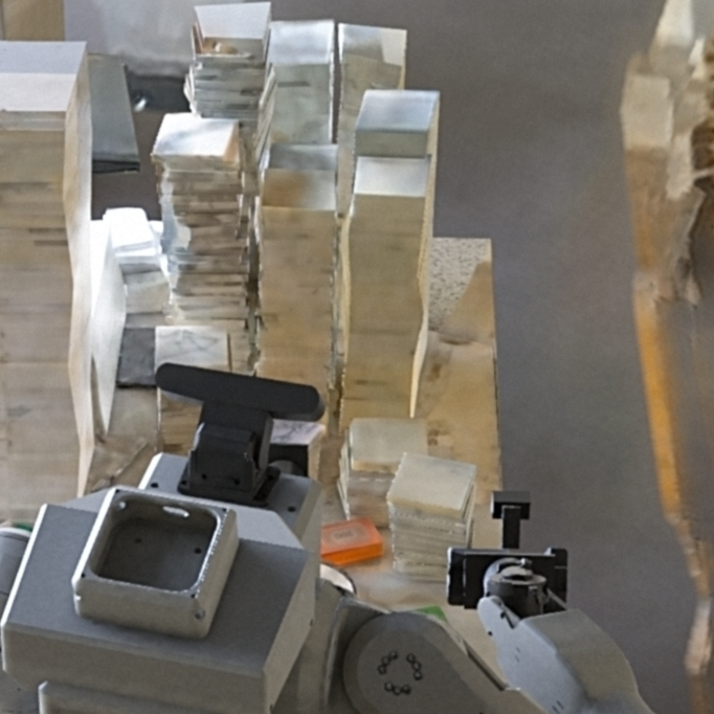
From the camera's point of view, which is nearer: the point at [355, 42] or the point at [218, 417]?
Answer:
The point at [218, 417].
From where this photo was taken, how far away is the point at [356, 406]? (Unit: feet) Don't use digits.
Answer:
Twelve feet.
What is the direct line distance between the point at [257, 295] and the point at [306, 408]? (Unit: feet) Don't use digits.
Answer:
Four feet.
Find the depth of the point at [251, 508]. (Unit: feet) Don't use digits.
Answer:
Eight feet.
